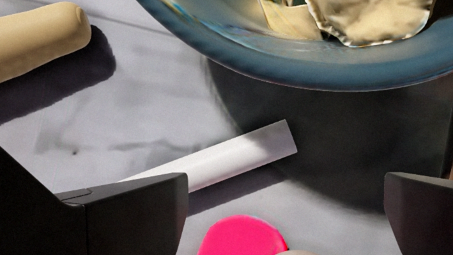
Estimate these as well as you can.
the light dough scrap gripper-relative location	2 cm right, 6 cm up, 13 cm forward
the white rolling pin at pixel <205, 163> distance from fingertips	12 cm
side offset from the fingertips to the dough portion	15 cm left
sideways move to pixel <227, 127>	3 cm left
